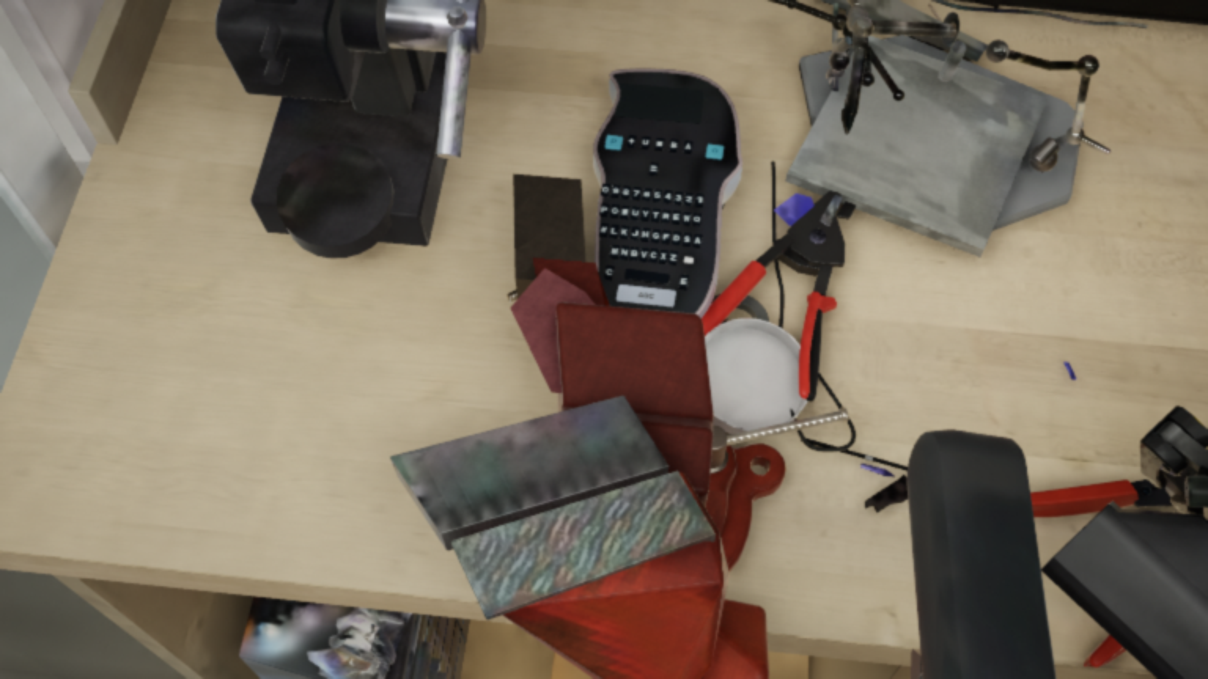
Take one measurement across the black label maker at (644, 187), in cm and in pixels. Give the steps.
Physical size ≈ 9.3 cm
Edges: (597, 182), (728, 198)
Size in the image = √((728 - 597)² + (198 - 182)²) = 132 px
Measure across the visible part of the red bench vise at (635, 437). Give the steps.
Physical size ≈ 20.4 cm
Edges: (545, 644), (690, 313)
Size in the image = √((690 - 545)² + (644 - 313)²) = 361 px
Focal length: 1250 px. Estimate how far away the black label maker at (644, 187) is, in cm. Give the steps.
Depth = focal length × physical size / size in the image = 1250 × 9.3 / 132 = 88.1 cm
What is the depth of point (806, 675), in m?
1.35
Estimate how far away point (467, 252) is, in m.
0.90
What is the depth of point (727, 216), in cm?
91.2
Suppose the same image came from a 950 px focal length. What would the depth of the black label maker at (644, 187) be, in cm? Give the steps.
Depth = focal length × physical size / size in the image = 950 × 9.3 / 132 = 66.9 cm
